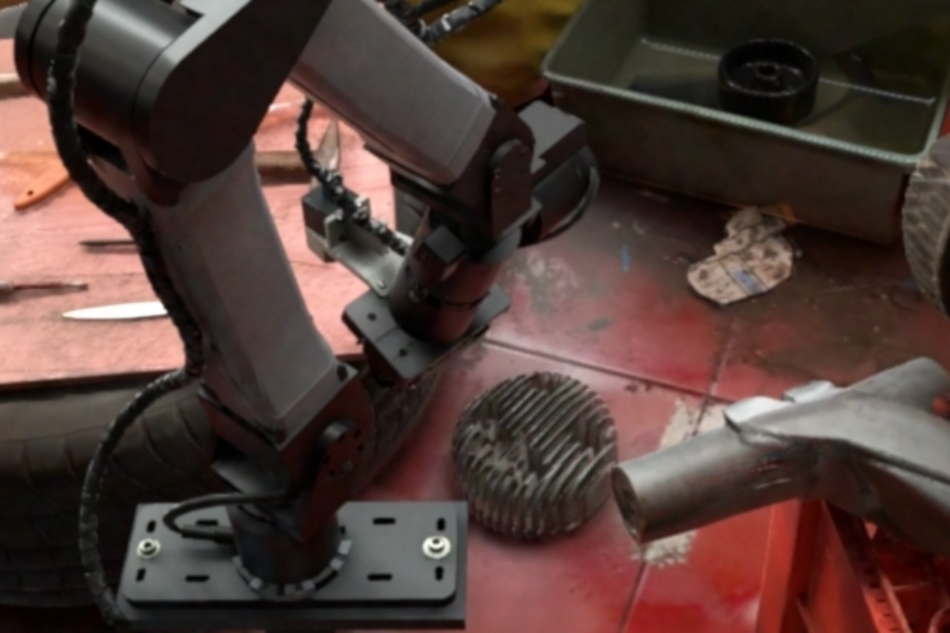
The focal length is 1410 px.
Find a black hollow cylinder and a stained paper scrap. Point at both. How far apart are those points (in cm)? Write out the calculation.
Black hollow cylinder: pixel (769, 85), depth ≈ 145.0 cm
Stained paper scrap: pixel (737, 256), depth ≈ 132.3 cm
Offset across the image ≈ 18.7 cm
Depth offset = 145.0 - 132.3 = 12.7 cm
Distance = sqrt(offset across the image^2 + depth offset^2) = sqrt(18.7^2 + 12.7^2) = 22.6 cm
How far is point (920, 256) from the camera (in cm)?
77.7
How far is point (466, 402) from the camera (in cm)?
123.3
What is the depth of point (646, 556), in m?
1.103
